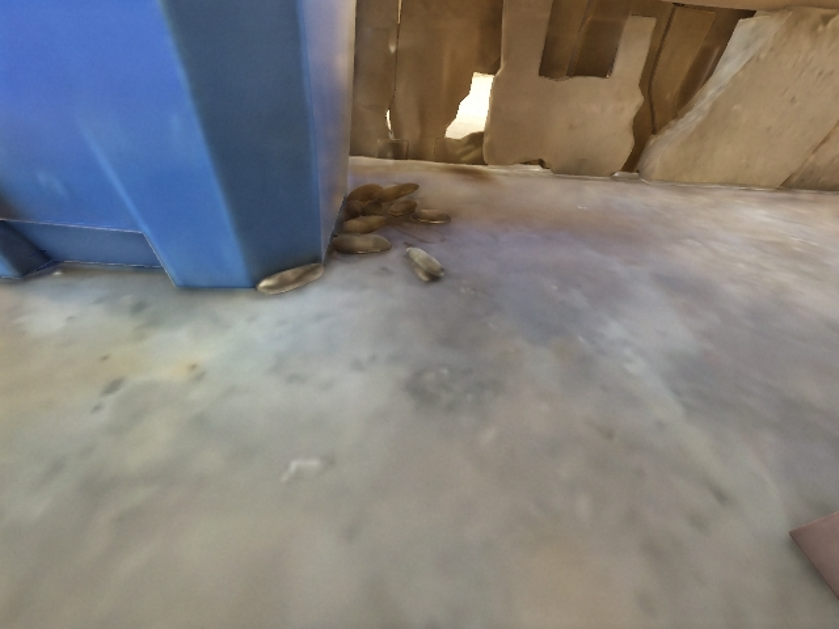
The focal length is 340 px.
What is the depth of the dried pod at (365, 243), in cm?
27.0
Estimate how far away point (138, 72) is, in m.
0.14
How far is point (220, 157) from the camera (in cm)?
16.8
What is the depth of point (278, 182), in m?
0.20
